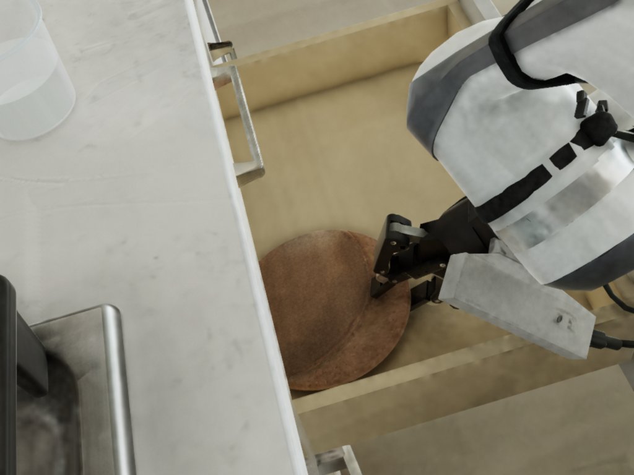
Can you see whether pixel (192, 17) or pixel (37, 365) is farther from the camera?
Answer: pixel (192, 17)
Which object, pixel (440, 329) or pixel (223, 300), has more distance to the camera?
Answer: pixel (440, 329)
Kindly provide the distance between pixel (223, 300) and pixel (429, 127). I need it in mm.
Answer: about 175 millimetres
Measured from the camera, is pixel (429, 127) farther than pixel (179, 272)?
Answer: yes
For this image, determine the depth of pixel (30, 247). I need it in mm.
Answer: about 417 millimetres
